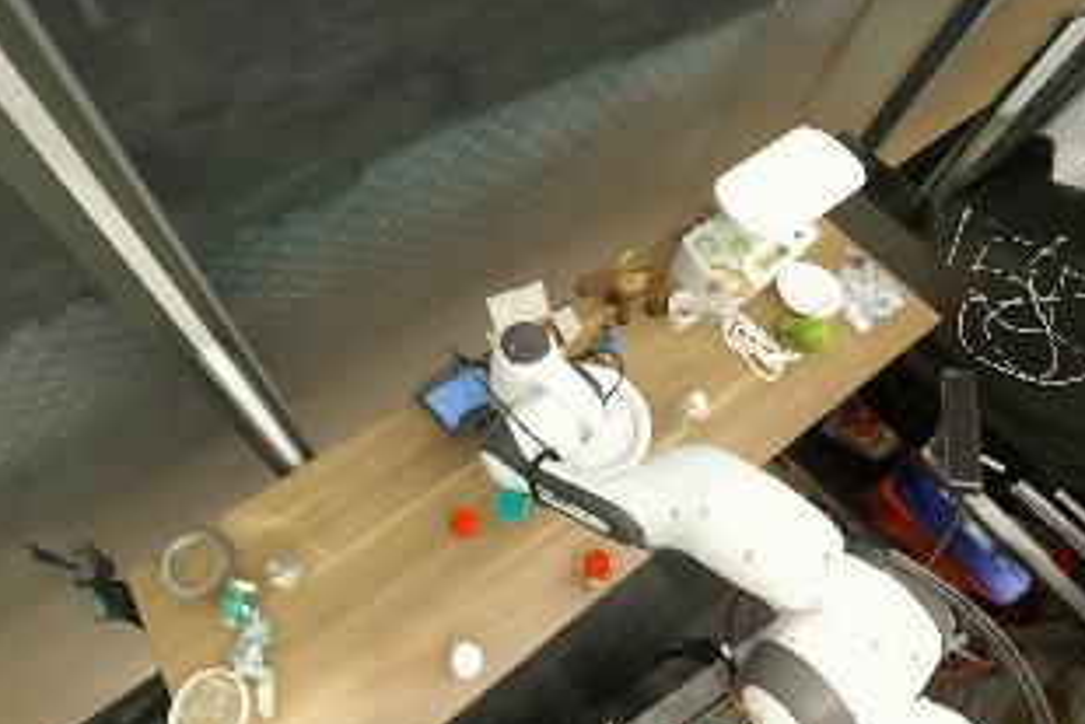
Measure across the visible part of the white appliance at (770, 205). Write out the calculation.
True size ≈ 36.7 cm
Edge pixels: (686, 289), (836, 140)
Size in pixels = √((836 - 686)² + (289 - 140)²) = 211 px
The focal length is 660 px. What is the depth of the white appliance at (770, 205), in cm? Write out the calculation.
Distance from the camera = focal length · true size / size in pixels = 660 · 36.7 / 211 = 114.8 cm
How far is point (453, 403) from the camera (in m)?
1.128
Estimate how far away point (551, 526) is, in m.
1.109
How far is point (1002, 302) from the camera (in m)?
1.475
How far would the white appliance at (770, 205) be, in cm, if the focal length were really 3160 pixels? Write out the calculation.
Distance from the camera = focal length · true size / size in pixels = 3160 · 36.7 / 211 = 549.6 cm
